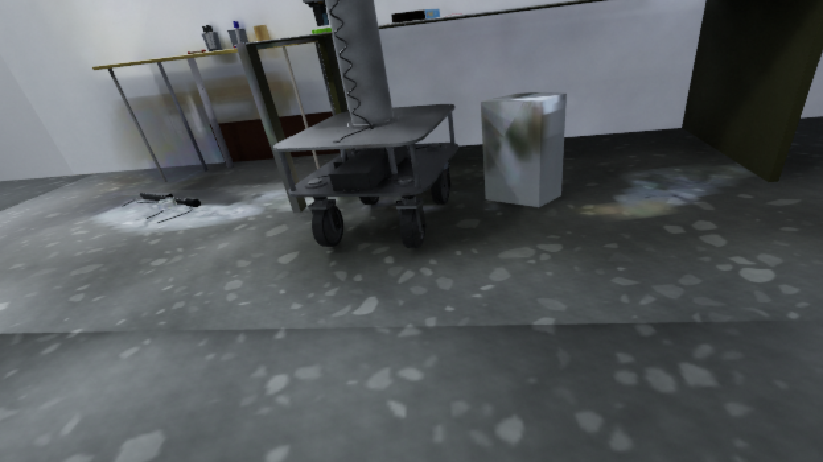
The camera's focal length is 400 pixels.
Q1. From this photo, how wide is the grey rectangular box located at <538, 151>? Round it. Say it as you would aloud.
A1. thirty-three centimetres

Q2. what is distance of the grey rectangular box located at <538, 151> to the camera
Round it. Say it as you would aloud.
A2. one hundred sixty-one centimetres

